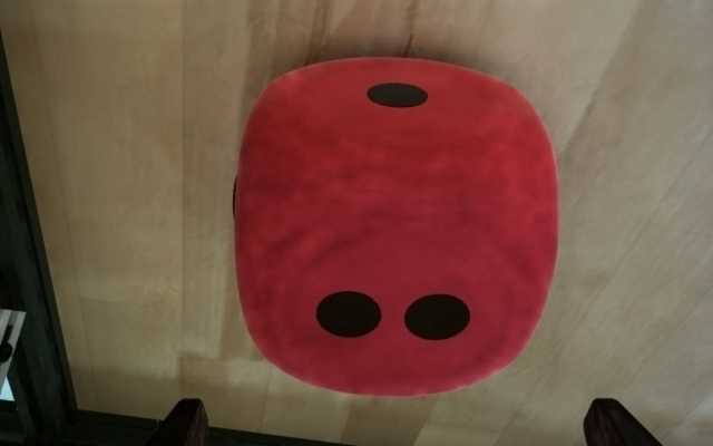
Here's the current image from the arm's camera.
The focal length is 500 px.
What's the distance between the gripper's fingertips and point (263, 30)? A rough figure will do. Reply in plain English.

5 in.

Robot, is the large red die at (363, 209) under 0.8 in from your finger tips?

No

Is point (491, 414) located on the left relative to the gripper in this image?

No

Forward gap along the gripper's pointing direction between gripper tips and point (350, 228)? A rough figure will do. Reply in plain English.

Close to 1 in.

